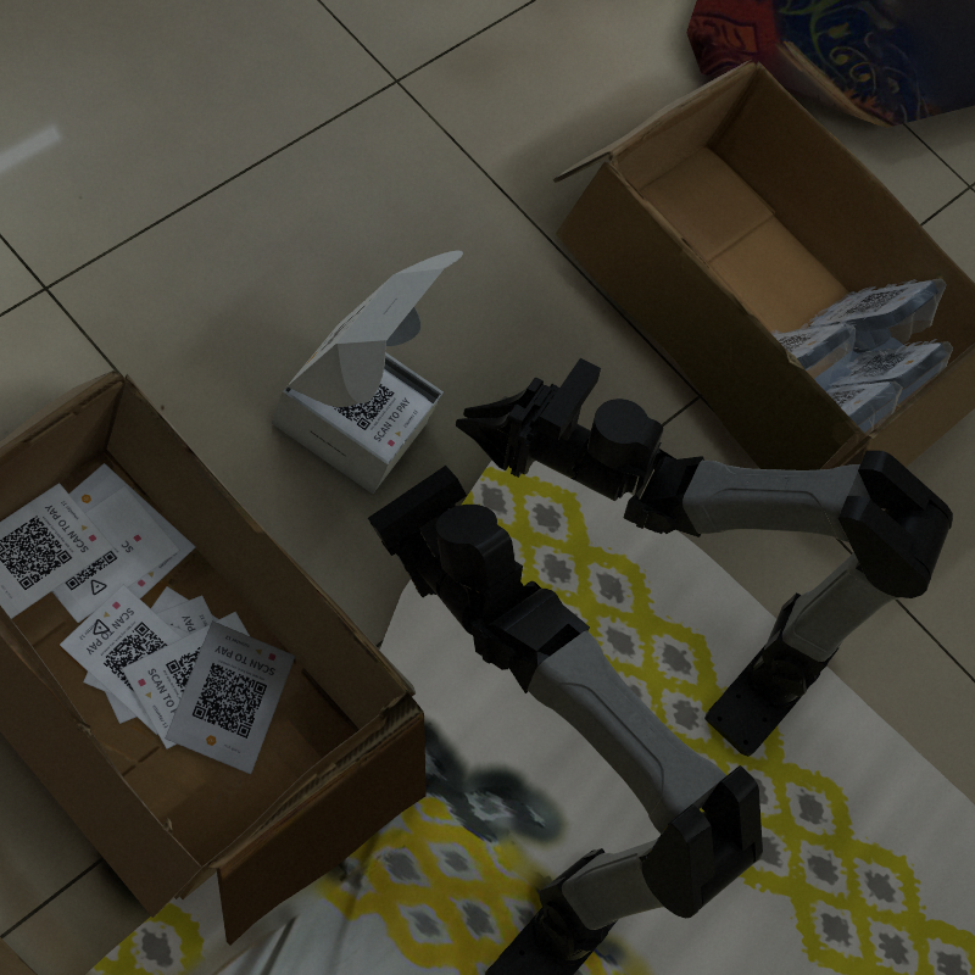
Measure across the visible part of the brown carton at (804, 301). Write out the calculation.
Actual size ≈ 54.5 cm
Opposite edges: (645, 120), (930, 444)
Size in pixels = √((930 − 645)² + (444 − 120)²) = 432 px
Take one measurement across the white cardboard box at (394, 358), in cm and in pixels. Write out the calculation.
Actual size ≈ 15.5 cm
Opposite edges: (342, 319), (441, 394)
Size in pixels = √((441 − 342)² + (394 − 319)²) = 124 px
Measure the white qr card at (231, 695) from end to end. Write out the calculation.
Actual size ≈ 14.8 cm
Opposite edges: (207, 756), (255, 638)
Size in pixels = √((255 − 207)² + (756 − 638)²) = 127 px
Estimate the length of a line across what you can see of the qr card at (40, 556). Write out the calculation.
Actual size ≈ 10.2 cm
Opposite edges: (11, 514), (60, 584)
Size in pixels = √((60 − 11)² + (584 − 514)²) = 85 px
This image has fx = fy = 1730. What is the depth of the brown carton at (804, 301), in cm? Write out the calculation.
Distance = focal length × actual size ÷ size in pixels = 1730 × 54.5 ÷ 432 = 218.3 cm
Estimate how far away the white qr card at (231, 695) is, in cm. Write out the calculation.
Distance = focal length × actual size ÷ size in pixels = 1730 × 14.8 ÷ 127 = 201.6 cm
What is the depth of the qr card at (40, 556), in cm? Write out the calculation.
Distance = focal length × actual size ÷ size in pixels = 1730 × 10.2 ÷ 85 = 207.6 cm
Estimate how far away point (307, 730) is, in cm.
194.3
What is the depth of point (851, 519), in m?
1.68
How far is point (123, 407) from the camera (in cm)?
195.0
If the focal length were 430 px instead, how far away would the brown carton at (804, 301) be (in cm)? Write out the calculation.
Distance = focal length × actual size ÷ size in pixels = 430 × 54.5 ÷ 432 = 54.2 cm
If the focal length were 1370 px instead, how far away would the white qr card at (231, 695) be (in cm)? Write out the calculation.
Distance = focal length × actual size ÷ size in pixels = 1370 × 14.8 ÷ 127 = 159.7 cm
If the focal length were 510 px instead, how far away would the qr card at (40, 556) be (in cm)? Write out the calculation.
Distance = focal length × actual size ÷ size in pixels = 510 × 10.2 ÷ 85 = 61.2 cm
